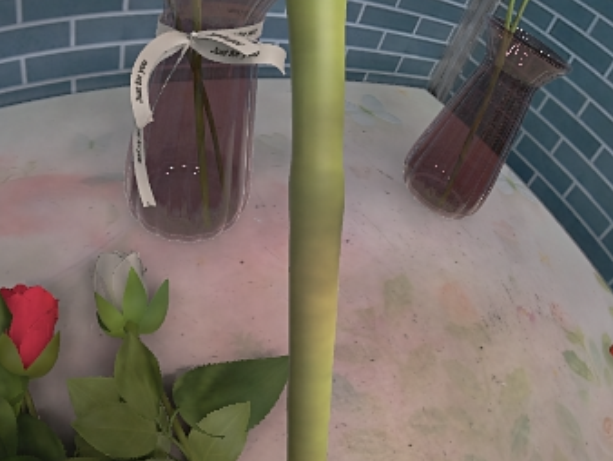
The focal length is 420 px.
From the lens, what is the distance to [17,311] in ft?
0.666

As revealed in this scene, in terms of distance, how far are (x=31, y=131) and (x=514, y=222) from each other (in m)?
0.584

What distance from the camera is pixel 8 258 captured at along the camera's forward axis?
0.269 m

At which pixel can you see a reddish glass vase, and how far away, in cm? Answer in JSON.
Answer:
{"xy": [187, 164], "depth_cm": 27.0}

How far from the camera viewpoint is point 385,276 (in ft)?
1.199

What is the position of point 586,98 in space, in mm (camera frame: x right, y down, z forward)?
(436, -225, 545)

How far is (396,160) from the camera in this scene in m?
0.512

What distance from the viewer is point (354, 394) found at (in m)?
0.276

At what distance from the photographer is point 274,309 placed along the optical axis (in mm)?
308

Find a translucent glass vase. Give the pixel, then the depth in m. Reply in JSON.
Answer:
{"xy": [468, 151], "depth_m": 0.396}

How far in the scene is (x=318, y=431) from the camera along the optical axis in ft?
0.178

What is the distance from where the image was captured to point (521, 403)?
31.1cm

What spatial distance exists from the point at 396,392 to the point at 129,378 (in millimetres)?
188

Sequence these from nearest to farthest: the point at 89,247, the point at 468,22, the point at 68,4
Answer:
the point at 89,247 < the point at 68,4 < the point at 468,22

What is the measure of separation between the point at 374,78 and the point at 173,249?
0.540 m

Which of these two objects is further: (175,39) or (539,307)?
(539,307)

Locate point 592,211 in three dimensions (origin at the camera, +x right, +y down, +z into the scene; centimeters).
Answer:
(45.6, -4.9, 57.0)

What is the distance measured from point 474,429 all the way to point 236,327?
199 millimetres
